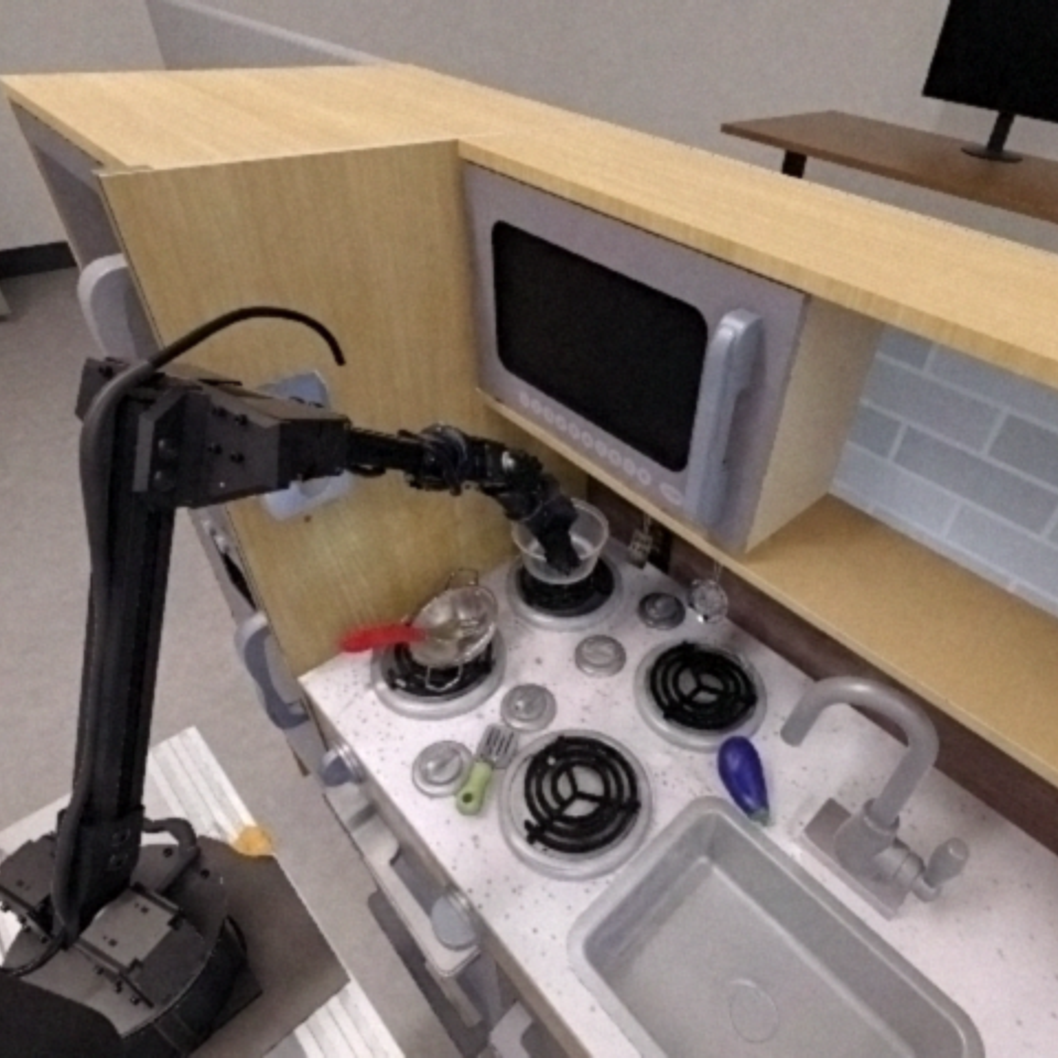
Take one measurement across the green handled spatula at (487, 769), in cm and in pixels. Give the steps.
Actual span ≈ 8.9 cm
Edges: (468, 815), (506, 725)
Apparent span = sqrt((506 - 468)^2 + (815 - 725)^2) = 98 px
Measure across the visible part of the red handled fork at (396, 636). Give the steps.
Actual span ≈ 13.4 cm
Edges: (337, 643), (480, 627)
Apparent span = sqrt((480 - 337)^2 + (643 - 627)^2) = 144 px
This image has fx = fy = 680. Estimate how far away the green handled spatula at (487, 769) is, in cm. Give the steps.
Distance from the camera = focal length * actual span / apparent span = 680 * 8.9 / 98 = 61.8 cm
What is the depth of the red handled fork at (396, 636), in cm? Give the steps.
Distance from the camera = focal length * actual span / apparent span = 680 * 13.4 / 144 = 63.3 cm
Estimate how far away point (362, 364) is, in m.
0.55
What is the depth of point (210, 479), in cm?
29.1
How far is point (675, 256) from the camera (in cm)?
41.6
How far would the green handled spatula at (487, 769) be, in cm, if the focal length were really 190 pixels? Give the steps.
Distance from the camera = focal length * actual span / apparent span = 190 * 8.9 / 98 = 17.3 cm
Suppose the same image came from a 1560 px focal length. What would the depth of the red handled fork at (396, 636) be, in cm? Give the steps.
Distance from the camera = focal length * actual span / apparent span = 1560 * 13.4 / 144 = 145.2 cm
